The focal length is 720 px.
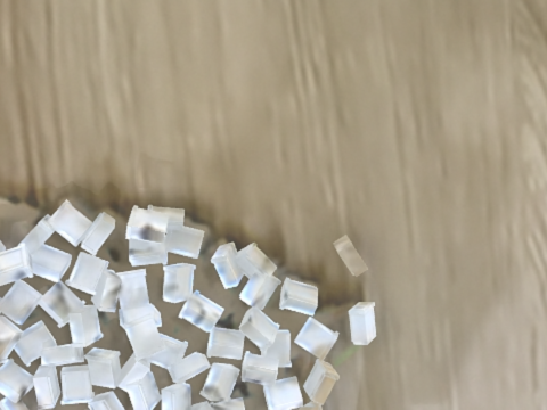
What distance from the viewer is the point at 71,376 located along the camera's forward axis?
0.624 ft

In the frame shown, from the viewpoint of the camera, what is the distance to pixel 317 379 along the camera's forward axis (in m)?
0.191

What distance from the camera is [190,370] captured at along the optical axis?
187 mm

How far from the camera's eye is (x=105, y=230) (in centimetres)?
18.1

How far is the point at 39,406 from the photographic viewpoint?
0.187 meters

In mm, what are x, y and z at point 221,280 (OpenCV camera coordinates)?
(-13, 19, 184)

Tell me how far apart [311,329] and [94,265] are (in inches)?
2.32

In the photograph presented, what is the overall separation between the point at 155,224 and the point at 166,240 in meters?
0.010

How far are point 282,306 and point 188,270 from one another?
0.026 metres

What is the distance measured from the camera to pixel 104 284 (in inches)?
7.21

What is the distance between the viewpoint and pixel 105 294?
18.3cm

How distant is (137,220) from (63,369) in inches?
1.90

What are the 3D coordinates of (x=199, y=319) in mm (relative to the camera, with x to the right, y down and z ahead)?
(-19, 29, 184)

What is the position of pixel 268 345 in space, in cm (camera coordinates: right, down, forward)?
(-0.1, 3.6, 18.6)

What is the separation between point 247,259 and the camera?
0.600ft

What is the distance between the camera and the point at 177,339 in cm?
19.3

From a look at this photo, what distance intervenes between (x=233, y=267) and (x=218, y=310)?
1.3cm
